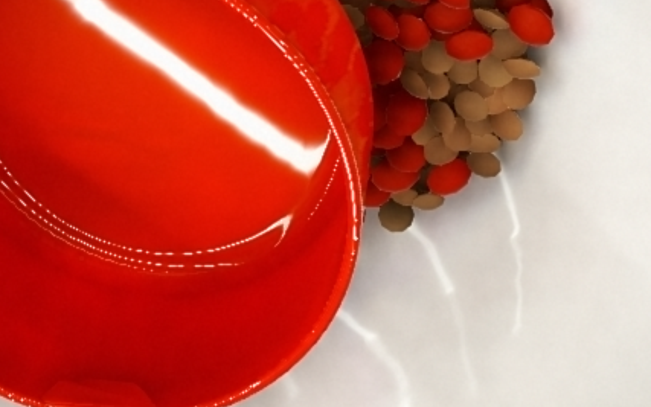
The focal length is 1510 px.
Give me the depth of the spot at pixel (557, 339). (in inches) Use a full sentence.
The image puts the spot at pixel (557, 339) at a depth of 9.2 in.
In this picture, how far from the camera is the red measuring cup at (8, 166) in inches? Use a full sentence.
The red measuring cup at (8, 166) sits 9.4 in from the camera.
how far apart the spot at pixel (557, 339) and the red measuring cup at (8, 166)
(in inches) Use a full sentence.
The spot at pixel (557, 339) and the red measuring cup at (8, 166) are 3.5 in apart.
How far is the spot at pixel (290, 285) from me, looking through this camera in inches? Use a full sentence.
In this image, the depth of the spot at pixel (290, 285) is roughly 8.9 in.
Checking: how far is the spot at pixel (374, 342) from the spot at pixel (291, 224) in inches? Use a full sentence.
The 3D distance between the spot at pixel (374, 342) and the spot at pixel (291, 224) comes to 1.2 in.
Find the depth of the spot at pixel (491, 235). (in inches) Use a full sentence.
From where the picture was taken, the spot at pixel (491, 235) is about 9.5 in away.
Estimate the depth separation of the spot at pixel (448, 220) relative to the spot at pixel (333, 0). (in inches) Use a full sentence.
Seen from the camera, the spot at pixel (448, 220) lies further off than the spot at pixel (333, 0) by about 1.4 in.
